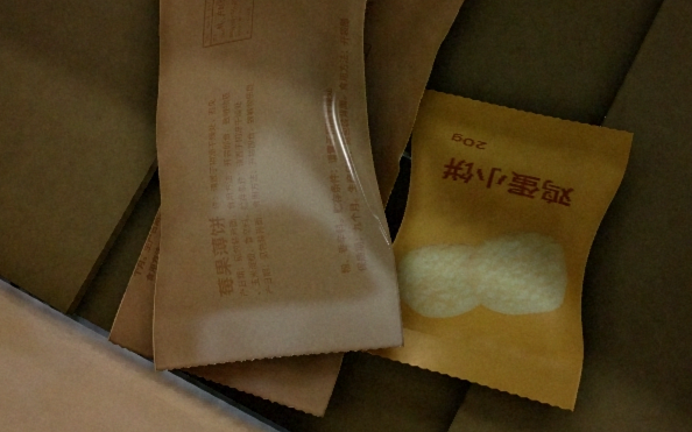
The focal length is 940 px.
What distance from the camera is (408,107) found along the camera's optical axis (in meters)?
0.238

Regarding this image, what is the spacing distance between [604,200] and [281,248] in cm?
7.9

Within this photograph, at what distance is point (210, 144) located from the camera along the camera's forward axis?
223 millimetres

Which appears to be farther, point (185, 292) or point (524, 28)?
point (524, 28)

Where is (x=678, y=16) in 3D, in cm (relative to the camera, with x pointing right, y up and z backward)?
(8.6, 5.1, -24.1)

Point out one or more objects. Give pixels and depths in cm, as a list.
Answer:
- small yellow packet (496, 327): 21.8 cm
- brown packet (240, 70): 22.5 cm

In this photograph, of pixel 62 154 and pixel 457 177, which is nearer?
pixel 457 177

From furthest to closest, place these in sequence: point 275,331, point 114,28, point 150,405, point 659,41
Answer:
point 114,28 → point 659,41 → point 275,331 → point 150,405

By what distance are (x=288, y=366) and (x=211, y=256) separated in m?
0.032

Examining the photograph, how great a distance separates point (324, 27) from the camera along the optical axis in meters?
0.223

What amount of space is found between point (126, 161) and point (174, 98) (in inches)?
1.30

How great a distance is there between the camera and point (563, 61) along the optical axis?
25.0 cm

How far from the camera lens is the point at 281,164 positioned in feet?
0.710

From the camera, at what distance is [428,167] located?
0.231 m

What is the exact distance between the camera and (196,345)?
0.221 metres

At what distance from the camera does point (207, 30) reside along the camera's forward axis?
232 mm

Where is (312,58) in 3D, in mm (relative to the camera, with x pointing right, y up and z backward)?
(-8, 37, -220)

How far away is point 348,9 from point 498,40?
0.164 feet
